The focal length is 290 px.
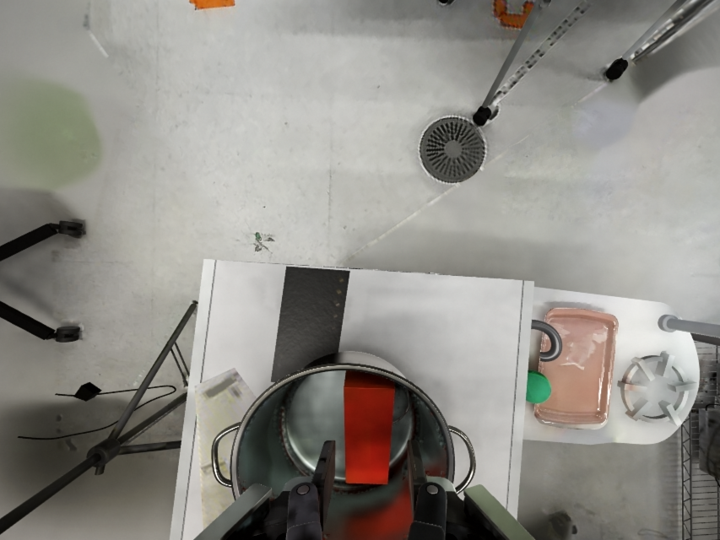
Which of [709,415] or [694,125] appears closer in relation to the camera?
[709,415]

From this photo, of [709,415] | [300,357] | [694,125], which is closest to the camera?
[300,357]

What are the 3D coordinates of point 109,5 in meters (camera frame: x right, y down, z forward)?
(-0.882, -0.936, 1.076)

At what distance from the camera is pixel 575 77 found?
1030 mm

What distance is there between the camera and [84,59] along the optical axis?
108.0cm

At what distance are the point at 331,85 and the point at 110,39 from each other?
789 millimetres

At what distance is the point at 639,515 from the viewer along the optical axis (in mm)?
1039

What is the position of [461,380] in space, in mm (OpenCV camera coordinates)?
(76, 83, 210)

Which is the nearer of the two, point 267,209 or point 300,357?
point 300,357

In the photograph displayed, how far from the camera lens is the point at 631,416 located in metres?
0.54

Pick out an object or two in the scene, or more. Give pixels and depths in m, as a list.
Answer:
- light stand [103, 457]: 0.721 m
- orange red block [365, 415]: 0.171 m

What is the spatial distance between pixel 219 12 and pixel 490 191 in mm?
1177

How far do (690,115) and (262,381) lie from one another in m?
1.70

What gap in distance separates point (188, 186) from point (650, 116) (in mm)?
1744

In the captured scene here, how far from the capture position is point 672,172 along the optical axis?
1.02 meters

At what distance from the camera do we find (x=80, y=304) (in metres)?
1.09

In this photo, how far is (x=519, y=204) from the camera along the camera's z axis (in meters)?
1.04

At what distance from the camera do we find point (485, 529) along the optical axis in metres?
0.10
